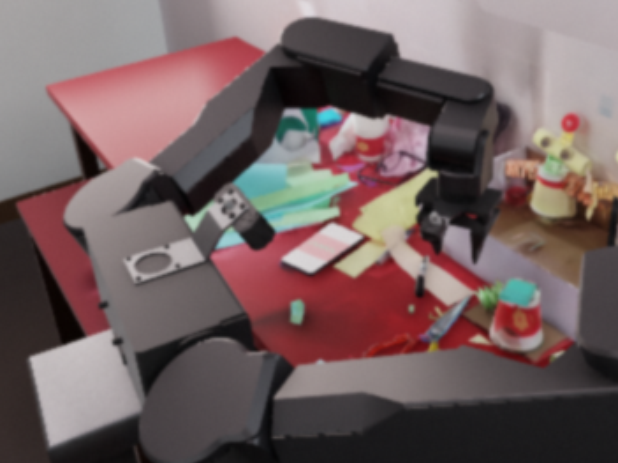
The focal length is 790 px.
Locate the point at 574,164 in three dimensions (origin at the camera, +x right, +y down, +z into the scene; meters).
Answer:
(0.445, -0.113, 1.313)

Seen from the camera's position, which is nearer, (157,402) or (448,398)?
(448,398)

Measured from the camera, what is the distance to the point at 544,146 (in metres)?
1.34

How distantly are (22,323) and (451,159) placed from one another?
1.91 meters

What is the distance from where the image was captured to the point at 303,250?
138.2 centimetres

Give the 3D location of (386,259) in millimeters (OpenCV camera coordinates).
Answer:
(131, 46, 1343)

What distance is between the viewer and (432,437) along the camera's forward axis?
1.899 feet

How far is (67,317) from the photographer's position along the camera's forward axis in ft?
7.79

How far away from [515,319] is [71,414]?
599 mm

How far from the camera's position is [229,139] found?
1050mm

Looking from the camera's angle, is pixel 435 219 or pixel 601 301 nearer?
pixel 601 301

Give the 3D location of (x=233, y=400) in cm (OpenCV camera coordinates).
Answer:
(-6.2, 13.7, 66.7)

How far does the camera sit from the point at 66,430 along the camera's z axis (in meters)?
0.82

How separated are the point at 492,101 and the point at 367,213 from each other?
45.7cm

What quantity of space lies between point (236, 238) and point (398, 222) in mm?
295

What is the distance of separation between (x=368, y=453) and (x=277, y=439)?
7.8 cm

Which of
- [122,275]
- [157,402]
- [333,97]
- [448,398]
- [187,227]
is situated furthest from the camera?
[333,97]

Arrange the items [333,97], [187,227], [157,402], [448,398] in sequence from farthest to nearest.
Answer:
[333,97]
[187,227]
[157,402]
[448,398]

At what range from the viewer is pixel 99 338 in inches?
37.02

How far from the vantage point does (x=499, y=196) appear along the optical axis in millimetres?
1037

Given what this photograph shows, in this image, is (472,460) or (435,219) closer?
(472,460)

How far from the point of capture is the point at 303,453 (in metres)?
0.64

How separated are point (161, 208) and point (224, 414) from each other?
0.36m
